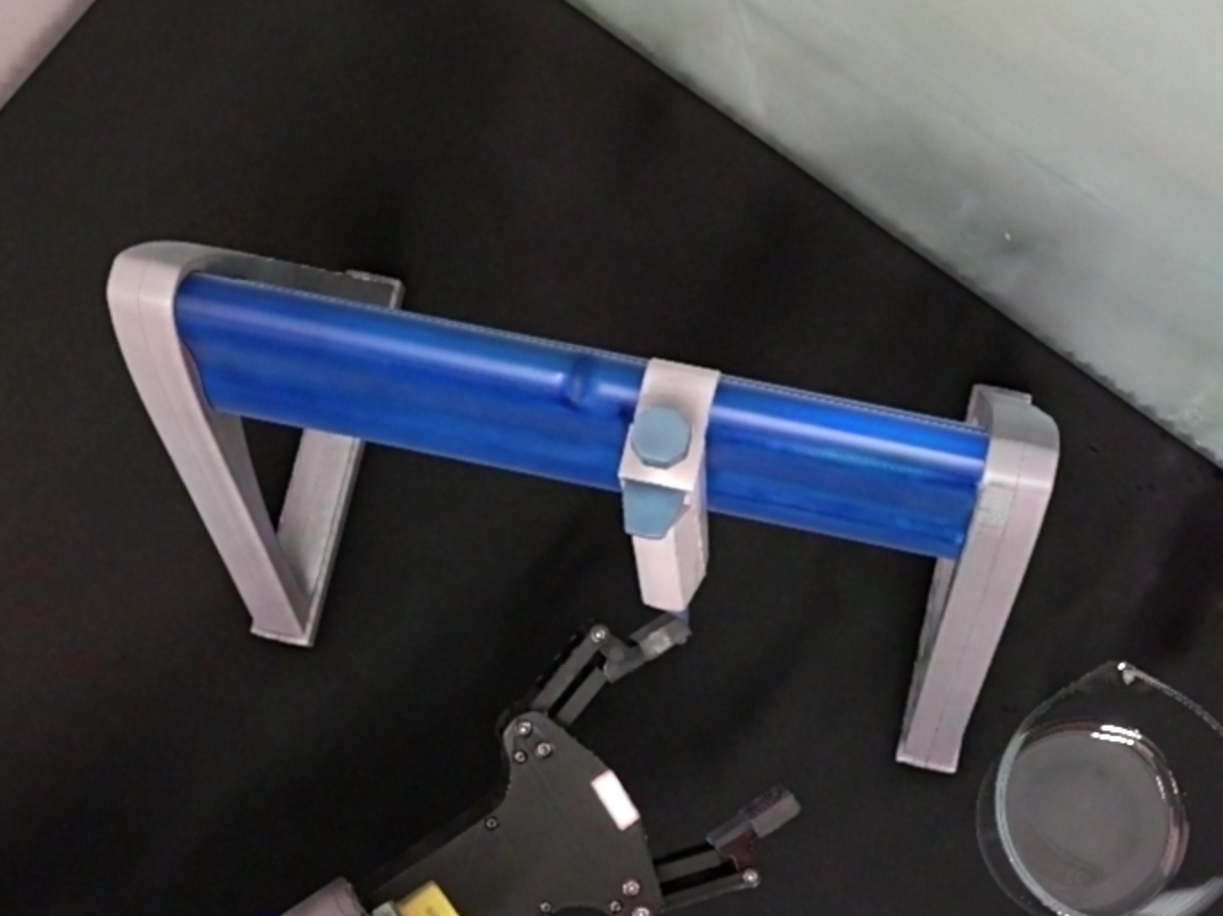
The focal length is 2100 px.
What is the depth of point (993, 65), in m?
0.72
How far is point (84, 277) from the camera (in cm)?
94.5
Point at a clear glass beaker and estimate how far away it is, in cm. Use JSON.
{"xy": [1070, 833], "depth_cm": 86.2}
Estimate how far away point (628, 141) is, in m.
0.95
